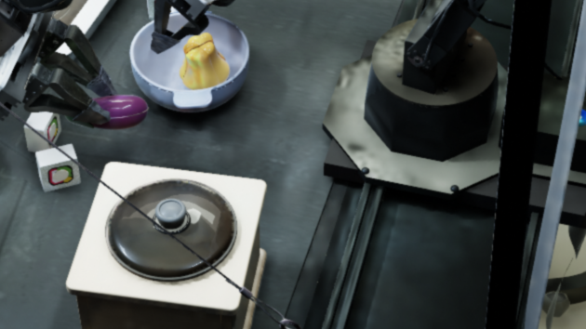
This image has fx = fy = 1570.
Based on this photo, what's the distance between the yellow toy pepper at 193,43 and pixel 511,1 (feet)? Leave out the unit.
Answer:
1.2
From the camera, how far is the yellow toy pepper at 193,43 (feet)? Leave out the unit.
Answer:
5.3
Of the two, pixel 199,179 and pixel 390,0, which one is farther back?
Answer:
pixel 390,0
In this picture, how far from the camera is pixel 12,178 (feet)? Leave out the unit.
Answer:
5.2
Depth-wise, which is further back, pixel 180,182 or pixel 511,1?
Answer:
pixel 511,1
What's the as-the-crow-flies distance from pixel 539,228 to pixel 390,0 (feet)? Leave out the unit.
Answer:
1.2
